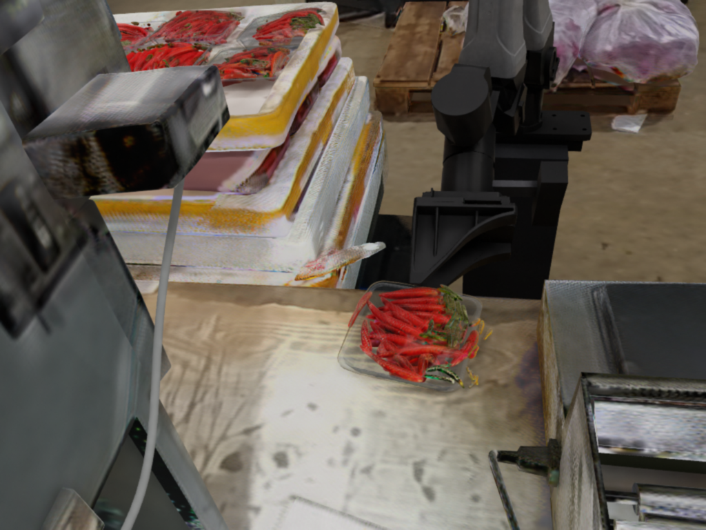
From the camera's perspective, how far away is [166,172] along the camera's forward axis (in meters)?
0.204

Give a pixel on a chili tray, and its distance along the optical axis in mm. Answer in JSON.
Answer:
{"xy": [411, 343], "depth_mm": 522}

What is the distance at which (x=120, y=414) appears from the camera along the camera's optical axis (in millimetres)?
261

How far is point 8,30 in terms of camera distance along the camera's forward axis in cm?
18.6

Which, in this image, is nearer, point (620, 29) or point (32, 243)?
point (32, 243)

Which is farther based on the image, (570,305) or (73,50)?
(570,305)

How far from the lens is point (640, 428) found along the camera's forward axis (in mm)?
306

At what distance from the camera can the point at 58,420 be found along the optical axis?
21.8cm

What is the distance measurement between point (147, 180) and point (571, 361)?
34.2 centimetres

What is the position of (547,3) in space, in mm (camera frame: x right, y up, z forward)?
(238, 321, 693)

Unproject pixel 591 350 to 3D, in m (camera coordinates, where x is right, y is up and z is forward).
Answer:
(0.182, -0.065, 0.433)

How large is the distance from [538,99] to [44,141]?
72.4 cm

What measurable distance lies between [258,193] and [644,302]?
411 millimetres

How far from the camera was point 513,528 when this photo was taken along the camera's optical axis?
0.374m

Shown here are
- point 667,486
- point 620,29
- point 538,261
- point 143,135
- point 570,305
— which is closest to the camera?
point 143,135

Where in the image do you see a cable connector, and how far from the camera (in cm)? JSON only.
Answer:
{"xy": [542, 459], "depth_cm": 40.6}

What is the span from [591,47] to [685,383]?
2.121 meters

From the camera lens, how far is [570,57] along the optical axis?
212.9 cm

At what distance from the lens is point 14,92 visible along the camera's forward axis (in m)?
0.192
